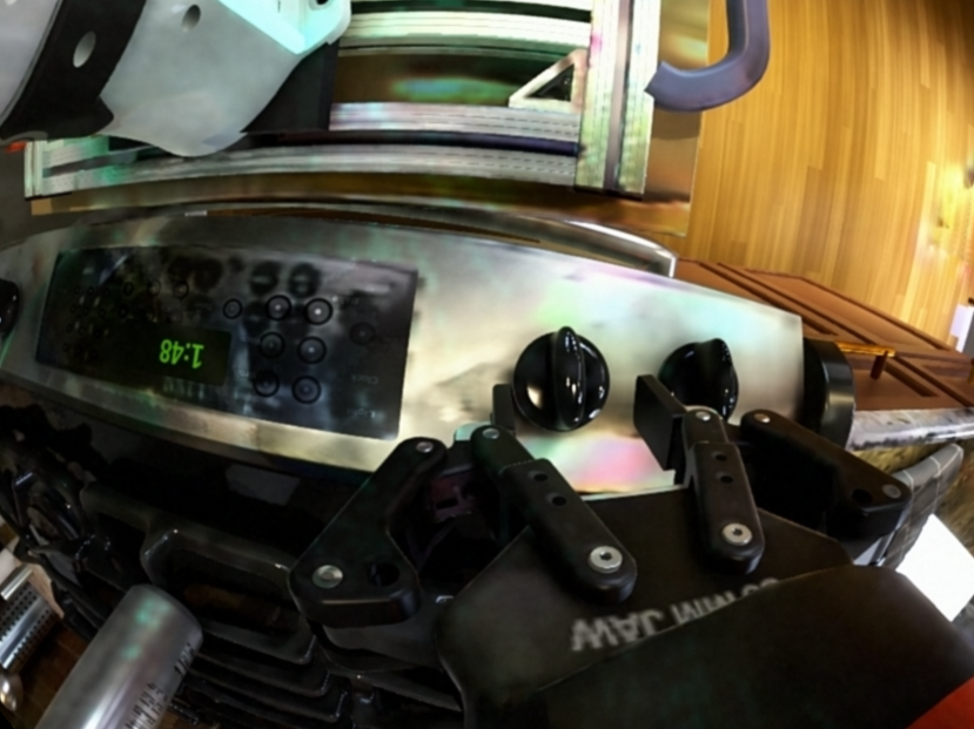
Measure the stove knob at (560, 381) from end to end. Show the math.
Physical size ≈ 4.7 cm
Edges: (526, 416), (596, 346)
Size in the image = √((596 − 526)² + (416 − 346)²) = 99 px
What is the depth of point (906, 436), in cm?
19.6
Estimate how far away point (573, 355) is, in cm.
17.8
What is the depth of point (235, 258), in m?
0.214
